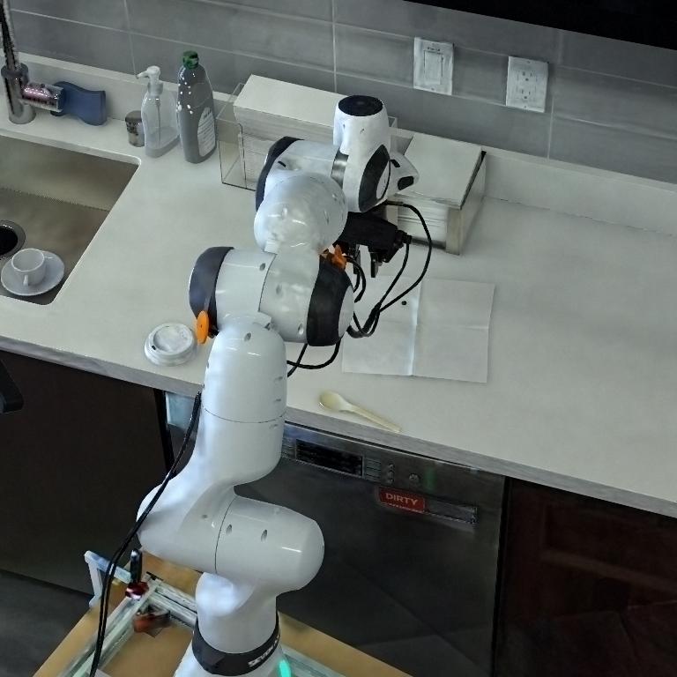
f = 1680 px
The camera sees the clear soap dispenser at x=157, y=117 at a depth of 3.11 meters.
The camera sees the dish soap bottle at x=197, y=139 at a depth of 3.11 meters.
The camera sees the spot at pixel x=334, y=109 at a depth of 2.97 meters.
